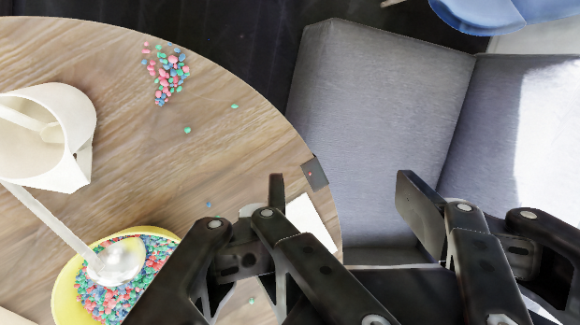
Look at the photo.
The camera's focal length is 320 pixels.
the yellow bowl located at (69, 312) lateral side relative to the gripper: Left
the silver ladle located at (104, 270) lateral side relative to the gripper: Left
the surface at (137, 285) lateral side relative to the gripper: Left
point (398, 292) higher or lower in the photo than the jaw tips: Lower
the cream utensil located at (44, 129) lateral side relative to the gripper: Left
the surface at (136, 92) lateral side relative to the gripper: Left
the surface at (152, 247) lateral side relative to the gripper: Left
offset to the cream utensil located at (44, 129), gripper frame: Left: 10.9 inches, down: 0.9 inches and forward: 6.9 inches
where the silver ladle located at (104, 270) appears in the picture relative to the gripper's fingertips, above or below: Below
